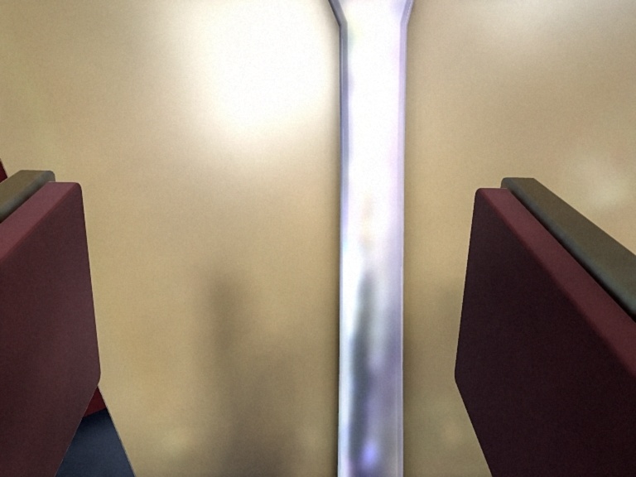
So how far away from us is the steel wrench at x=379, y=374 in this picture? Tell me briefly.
Close to 14.6 centimetres.
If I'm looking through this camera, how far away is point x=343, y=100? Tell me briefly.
Roughly 14.3 centimetres from the viewpoint.
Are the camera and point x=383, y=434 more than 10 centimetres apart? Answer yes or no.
Yes.
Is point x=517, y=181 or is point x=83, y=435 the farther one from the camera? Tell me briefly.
Looks like point x=83, y=435.
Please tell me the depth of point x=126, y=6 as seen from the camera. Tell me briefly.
14.6 centimetres, roughly.
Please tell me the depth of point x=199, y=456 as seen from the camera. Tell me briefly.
Roughly 15.2 centimetres.
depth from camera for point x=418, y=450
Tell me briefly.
About 15.2 centimetres.
